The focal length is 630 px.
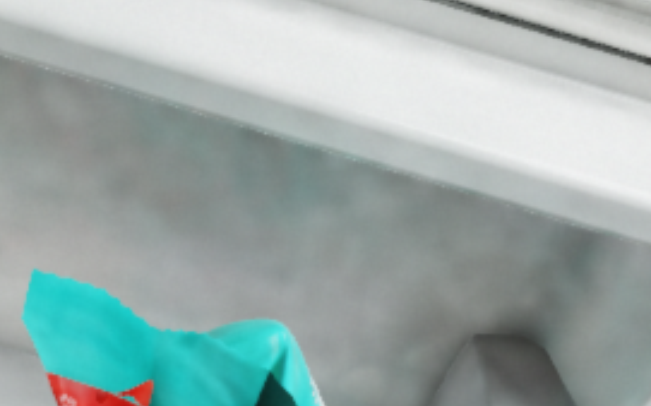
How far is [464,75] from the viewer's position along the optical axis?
0.610 feet

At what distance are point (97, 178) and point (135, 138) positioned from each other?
0.024 meters

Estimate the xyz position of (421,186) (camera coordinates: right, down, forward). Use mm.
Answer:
(32, -5, 226)

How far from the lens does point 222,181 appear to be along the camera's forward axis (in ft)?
0.753

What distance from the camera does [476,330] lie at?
0.251 m

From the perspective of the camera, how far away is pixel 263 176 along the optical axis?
0.748 feet

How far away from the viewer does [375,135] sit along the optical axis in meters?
0.156

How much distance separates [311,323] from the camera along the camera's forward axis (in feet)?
0.836

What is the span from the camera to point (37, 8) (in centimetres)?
15.1

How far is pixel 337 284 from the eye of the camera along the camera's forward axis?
246 mm

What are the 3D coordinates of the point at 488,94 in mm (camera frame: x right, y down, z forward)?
(43, -28, 180)

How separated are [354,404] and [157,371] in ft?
0.489

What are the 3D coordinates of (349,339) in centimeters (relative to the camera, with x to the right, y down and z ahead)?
(0.9, 5.7, 25.7)

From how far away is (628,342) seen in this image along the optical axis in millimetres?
198
